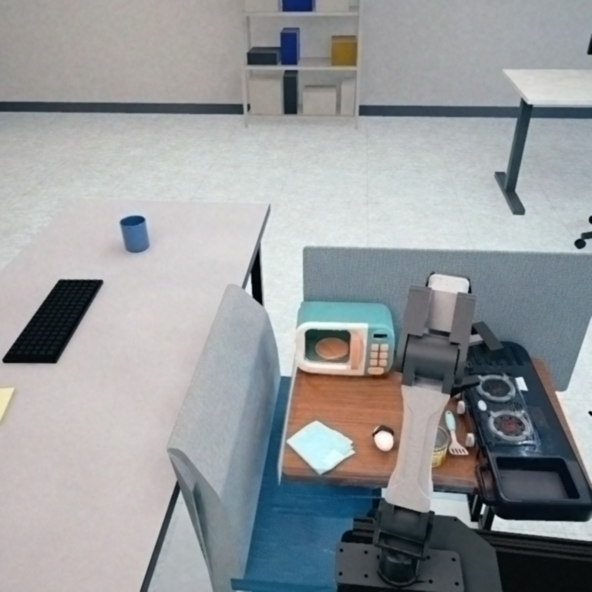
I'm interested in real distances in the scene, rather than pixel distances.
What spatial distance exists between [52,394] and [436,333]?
0.848 meters

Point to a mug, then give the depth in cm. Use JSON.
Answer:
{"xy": [140, 240], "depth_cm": 177.7}

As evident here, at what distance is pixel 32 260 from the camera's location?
1.772m

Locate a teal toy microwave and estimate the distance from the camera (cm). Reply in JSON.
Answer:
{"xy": [324, 341], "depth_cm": 130.0}

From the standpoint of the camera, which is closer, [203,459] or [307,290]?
[203,459]

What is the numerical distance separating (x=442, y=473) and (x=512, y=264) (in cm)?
48.8

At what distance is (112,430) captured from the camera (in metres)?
1.173

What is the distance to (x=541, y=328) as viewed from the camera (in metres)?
1.355

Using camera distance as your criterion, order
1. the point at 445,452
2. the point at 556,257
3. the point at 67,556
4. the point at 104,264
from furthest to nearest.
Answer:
the point at 104,264 > the point at 556,257 > the point at 445,452 > the point at 67,556

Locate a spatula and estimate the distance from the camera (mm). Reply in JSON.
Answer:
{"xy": [451, 422], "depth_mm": 1204}

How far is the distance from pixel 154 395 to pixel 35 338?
0.380 meters

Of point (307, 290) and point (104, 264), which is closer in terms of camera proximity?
point (307, 290)

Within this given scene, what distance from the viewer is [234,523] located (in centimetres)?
107.4

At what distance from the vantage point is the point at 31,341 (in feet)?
4.609

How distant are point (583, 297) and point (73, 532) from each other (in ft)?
3.814

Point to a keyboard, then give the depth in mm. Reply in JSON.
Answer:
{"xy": [52, 336], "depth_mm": 1411}

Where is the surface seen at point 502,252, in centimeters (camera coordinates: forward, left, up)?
(125.2, -45.5, 9.6)

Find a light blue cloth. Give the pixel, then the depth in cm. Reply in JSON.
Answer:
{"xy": [333, 450], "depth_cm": 114.7}

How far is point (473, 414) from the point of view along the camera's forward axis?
117.6cm

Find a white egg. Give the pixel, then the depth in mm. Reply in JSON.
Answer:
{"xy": [385, 442], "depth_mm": 1132}

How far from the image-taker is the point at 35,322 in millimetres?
1468

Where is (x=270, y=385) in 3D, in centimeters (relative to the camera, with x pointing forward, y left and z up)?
(146.2, 6.7, -23.1)

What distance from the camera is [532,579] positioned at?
962mm
